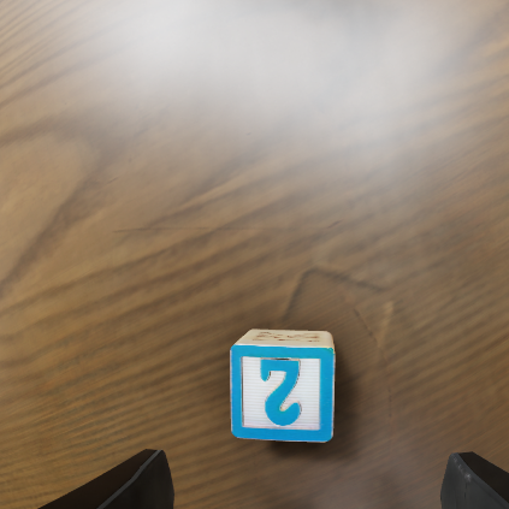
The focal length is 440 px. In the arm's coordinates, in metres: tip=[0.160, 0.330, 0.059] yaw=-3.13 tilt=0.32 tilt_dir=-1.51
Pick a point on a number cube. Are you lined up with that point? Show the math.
Number cube: at (268, 401)
Going straight down, the gripper lands at: (311, 414)
Error right in the picture ≈ -0.012 m
Error up in the picture ≈ 0.004 m
Picture right, in the arm's axes = (cos(yaw), sin(yaw)) = (cos(-3.13), sin(-3.13)) = (-1.000, -0.012)
Picture up, in the arm's axes = (-sin(yaw), cos(yaw)) = (0.012, -1.000)
Move = error right × picture right + error up × picture up = -0.012 × (-1.000, -0.012) + 0.004 × (0.012, -1.000) = (0.012, -0.004) m
Goal = tip + move = (0.160, 0.330) + (0.012, -0.004) = (0.172, 0.326) m
Length of the move = √(0.012² + (-0.004)²) = 0.013 m
Lined up (within 0.02 m)? 0.013 < 0.02, so yes
